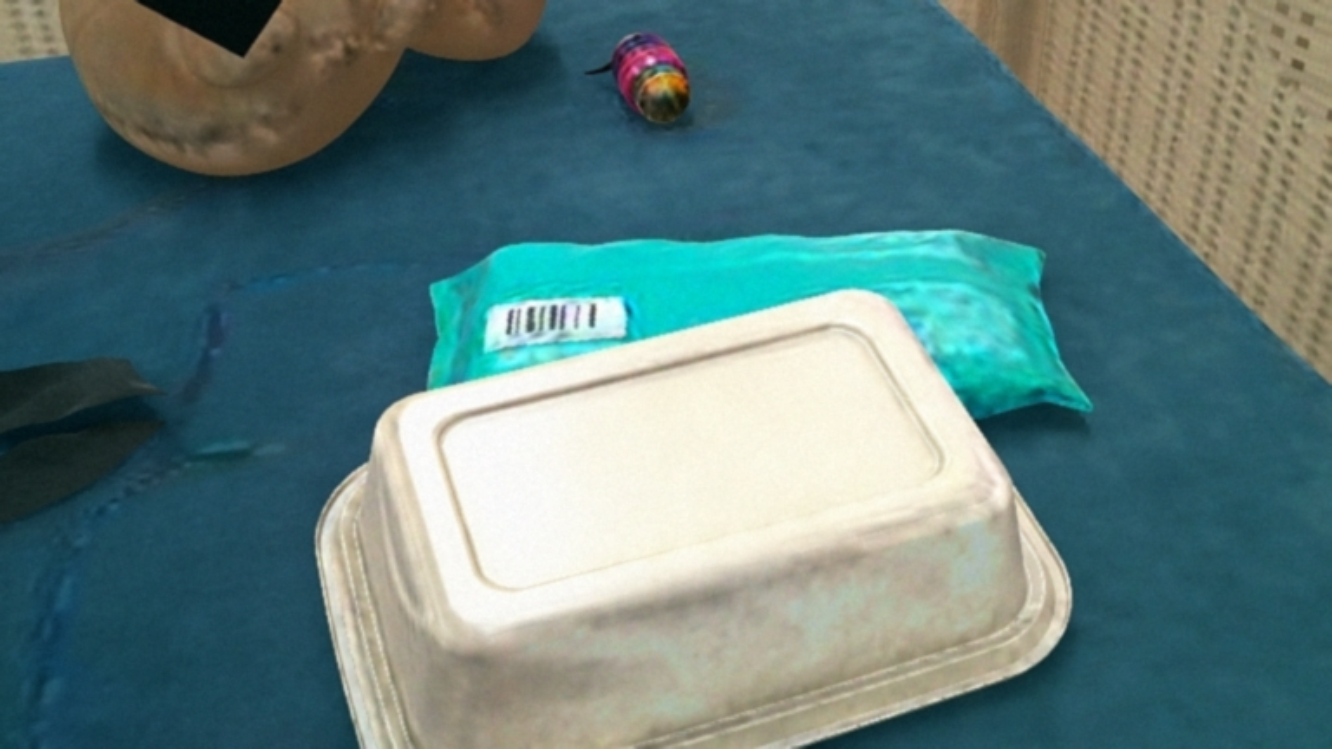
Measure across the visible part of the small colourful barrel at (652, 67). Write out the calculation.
True size: about 3.2 cm
Edges: (627, 102), (669, 45)
Size in the image = sqrt((669 - 627)^2 + (102 - 45)^2) = 71 px
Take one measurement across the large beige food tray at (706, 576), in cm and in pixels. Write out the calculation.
True size: about 17.8 cm
Edges: (332, 637), (1008, 473)
Size in the image = sqrt((1008 - 332)^2 + (637 - 473)^2) = 696 px
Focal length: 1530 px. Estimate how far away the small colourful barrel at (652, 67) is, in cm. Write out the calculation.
Distance = focal length * true size / size in the image = 1530 * 3.2 / 71 = 69.0 cm
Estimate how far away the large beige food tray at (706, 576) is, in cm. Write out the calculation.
Distance = focal length * true size / size in the image = 1530 * 17.8 / 696 = 39.1 cm
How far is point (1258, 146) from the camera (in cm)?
111.6
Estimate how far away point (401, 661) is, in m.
0.38
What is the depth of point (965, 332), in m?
0.48
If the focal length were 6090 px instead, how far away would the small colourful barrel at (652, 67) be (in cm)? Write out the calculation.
Distance = focal length * true size / size in the image = 6090 * 3.2 / 71 = 274.5 cm
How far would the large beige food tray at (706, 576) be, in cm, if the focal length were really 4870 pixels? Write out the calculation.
Distance = focal length * true size / size in the image = 4870 * 17.8 / 696 = 124.5 cm
